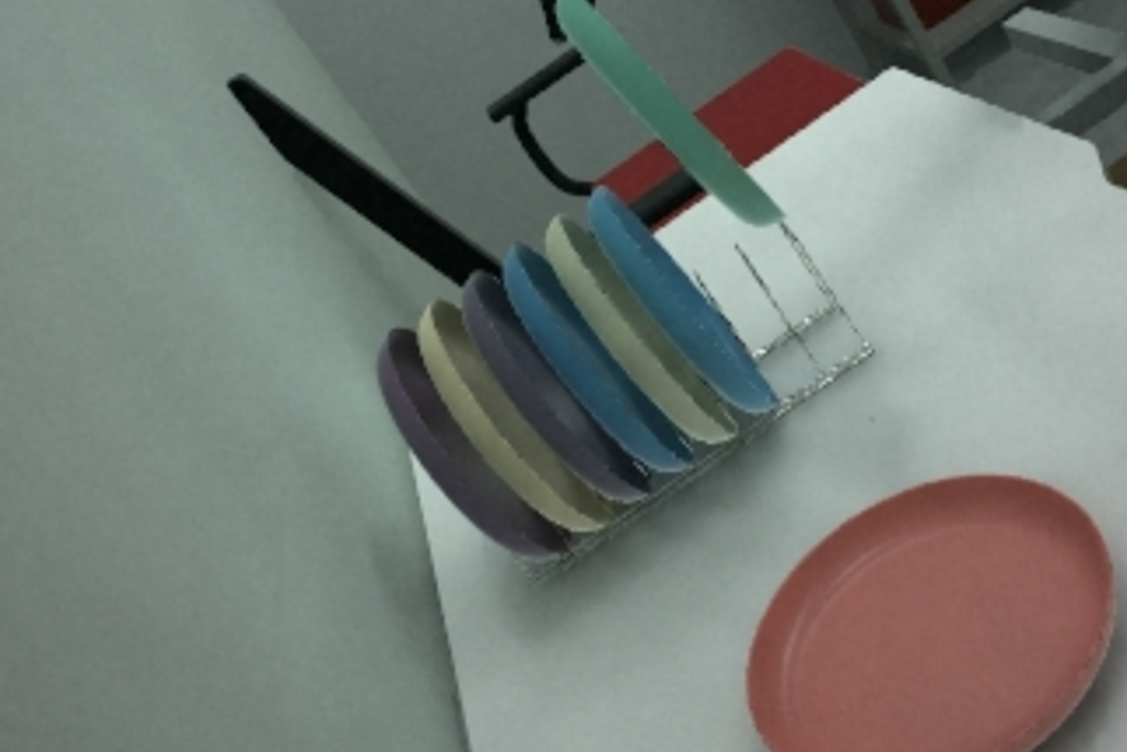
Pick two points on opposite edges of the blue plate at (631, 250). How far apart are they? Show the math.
Physical size ≈ 18.3 cm
Edges: (591, 198), (762, 412)
Size in the image = √((762 − 591)² + (412 − 198)²) = 274 px
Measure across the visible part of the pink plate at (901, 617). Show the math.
Physical size ≈ 19.7 cm
Edges: (763, 741), (1102, 537)
Size in the image = √((1102 − 763)² + (741 − 537)²) = 396 px
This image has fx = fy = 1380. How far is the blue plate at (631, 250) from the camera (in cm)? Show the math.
Distance = focal length × physical size ÷ size in the image = 1380 × 18.3 ÷ 274 = 92.2 cm
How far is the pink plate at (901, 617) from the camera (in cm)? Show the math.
Distance = focal length × physical size ÷ size in the image = 1380 × 19.7 ÷ 396 = 68.7 cm
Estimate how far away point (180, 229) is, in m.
1.04
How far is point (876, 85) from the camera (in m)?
1.34
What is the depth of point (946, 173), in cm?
111.1
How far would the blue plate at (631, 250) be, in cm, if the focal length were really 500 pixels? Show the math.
Distance = focal length × physical size ÷ size in the image = 500 × 18.3 ÷ 274 = 33.4 cm
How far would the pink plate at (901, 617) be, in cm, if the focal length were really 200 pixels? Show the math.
Distance = focal length × physical size ÷ size in the image = 200 × 19.7 ÷ 396 = 9.9 cm
